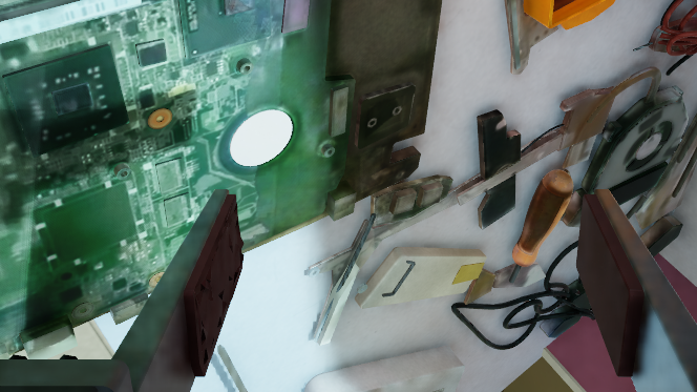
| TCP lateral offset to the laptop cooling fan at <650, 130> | right 174 mm |
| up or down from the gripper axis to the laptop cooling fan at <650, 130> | down |
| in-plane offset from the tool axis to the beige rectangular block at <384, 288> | left 13 mm; down 171 mm |
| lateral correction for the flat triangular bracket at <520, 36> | right 59 mm |
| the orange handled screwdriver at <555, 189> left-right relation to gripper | right |
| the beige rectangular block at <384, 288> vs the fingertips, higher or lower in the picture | lower |
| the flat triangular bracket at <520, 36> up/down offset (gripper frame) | down 12 mm |
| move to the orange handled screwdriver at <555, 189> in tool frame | right 98 mm; down 133 mm; forward 282 mm |
